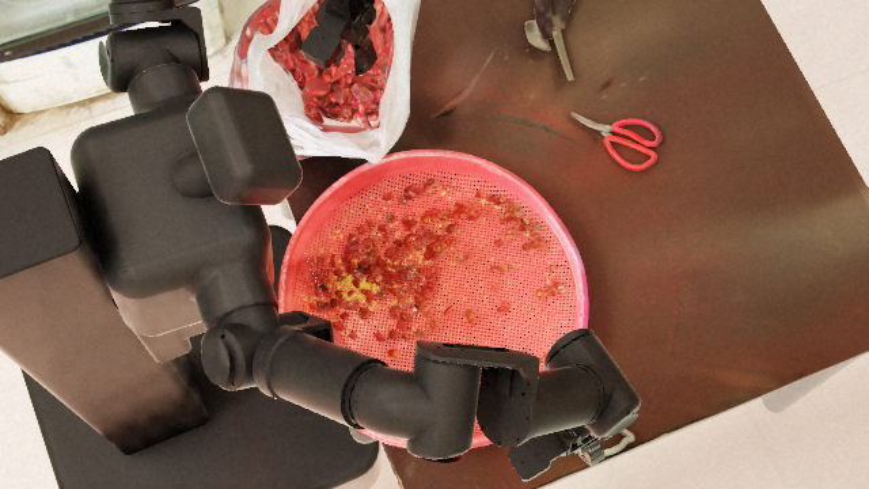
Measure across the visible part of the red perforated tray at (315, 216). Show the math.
Physical size ≈ 49.7 cm
Edges: (279, 272), (575, 244)
Size in the image = √((575 − 279)² + (272 − 244)²) = 297 px
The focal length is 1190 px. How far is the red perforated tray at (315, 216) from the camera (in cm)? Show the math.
Depth = focal length × physical size ÷ size in the image = 1190 × 49.7 ÷ 297 = 199.1 cm
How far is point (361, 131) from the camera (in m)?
2.046
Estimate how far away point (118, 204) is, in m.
1.530
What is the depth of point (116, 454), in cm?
235.9
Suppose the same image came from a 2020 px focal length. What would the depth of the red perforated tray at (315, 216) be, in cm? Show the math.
Depth = focal length × physical size ÷ size in the image = 2020 × 49.7 ÷ 297 = 338.0 cm
